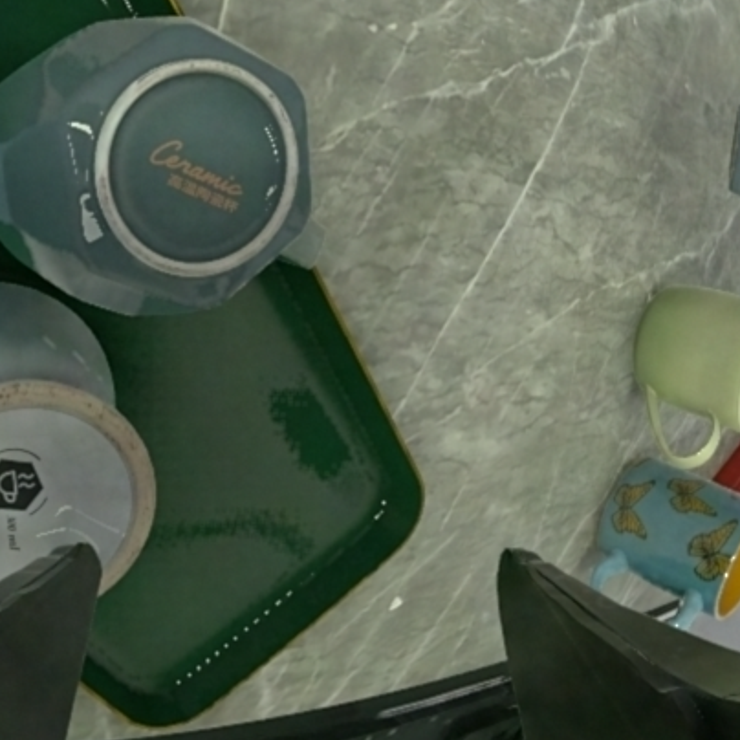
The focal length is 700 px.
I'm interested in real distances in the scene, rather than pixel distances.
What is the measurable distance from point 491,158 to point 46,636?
30.6cm

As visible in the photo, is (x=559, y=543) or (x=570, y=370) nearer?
(x=570, y=370)

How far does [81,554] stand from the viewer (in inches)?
5.03

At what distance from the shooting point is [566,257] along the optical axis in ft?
1.310

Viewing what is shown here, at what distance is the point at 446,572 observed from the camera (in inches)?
16.36

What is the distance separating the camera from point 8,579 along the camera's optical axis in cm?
10.6

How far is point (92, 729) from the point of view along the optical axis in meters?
0.300

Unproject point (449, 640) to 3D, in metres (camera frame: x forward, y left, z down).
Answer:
(0.442, -0.055, 0.178)

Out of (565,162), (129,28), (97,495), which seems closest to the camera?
(129,28)

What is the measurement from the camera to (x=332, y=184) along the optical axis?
11.57 inches

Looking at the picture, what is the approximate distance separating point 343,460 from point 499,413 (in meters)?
0.110

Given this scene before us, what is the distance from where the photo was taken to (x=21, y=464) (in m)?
0.165

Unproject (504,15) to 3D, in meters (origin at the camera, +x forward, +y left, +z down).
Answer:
(0.324, -0.073, -0.179)

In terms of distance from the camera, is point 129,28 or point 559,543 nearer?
point 129,28

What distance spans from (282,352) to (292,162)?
0.154 meters

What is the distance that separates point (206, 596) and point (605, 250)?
0.307m

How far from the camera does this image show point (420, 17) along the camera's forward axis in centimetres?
29.6
